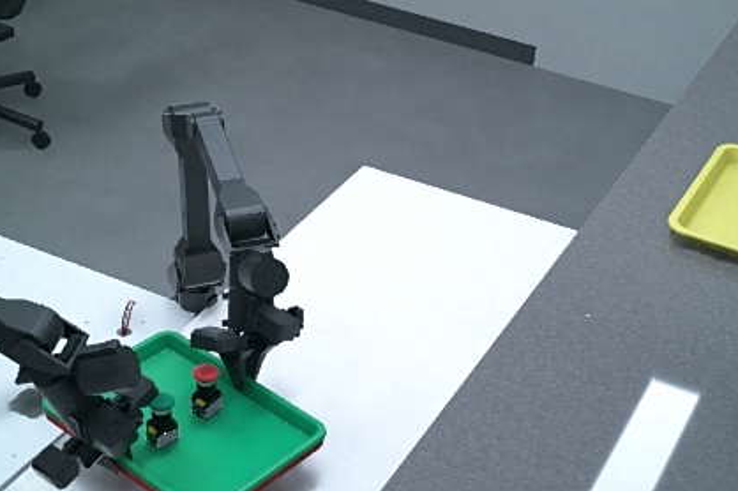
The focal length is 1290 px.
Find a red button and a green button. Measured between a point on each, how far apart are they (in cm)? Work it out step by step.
Red button: at (205, 375), depth ≈ 183.1 cm
Green button: at (163, 435), depth ≈ 179.9 cm
Gap in the image plane ≈ 9.9 cm
Depth gap = 183.1 − 179.9 = 3.2 cm
Distance = √(gap in the image plane² + depth gap²) = √(9.9² + 3.2²) = 10.4 cm
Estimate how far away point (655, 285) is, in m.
2.219
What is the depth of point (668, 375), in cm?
201.5
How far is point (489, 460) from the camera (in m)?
1.817
